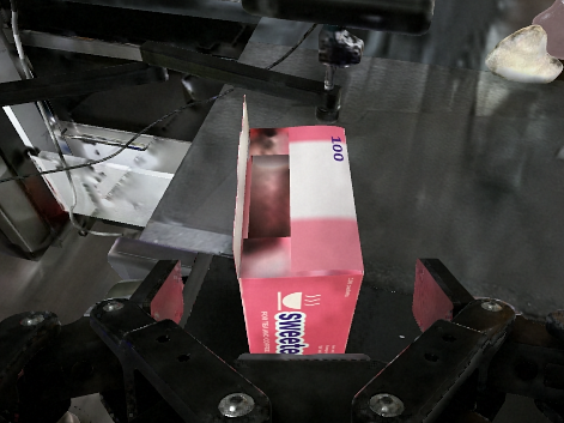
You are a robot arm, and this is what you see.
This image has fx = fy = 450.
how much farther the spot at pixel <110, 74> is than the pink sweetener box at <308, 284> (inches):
11.7
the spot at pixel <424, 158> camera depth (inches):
20.3
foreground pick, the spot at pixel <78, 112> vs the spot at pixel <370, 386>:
spot at pixel <370, 386>
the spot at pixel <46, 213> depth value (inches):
56.7
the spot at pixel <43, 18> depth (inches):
39.8
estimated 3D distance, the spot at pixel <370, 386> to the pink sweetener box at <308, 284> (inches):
6.5
